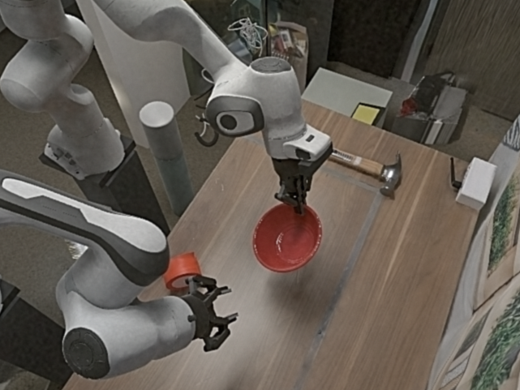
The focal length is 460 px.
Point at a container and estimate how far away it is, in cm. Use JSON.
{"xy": [437, 117], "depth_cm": 238.3}
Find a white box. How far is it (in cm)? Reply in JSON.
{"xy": [475, 175], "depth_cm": 128.5}
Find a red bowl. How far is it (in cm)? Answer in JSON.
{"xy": [296, 242], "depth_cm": 104.9}
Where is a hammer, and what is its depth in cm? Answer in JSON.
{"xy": [387, 173], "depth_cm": 129.7}
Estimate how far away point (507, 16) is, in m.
2.18
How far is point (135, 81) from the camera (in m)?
2.11
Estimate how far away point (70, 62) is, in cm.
100.4
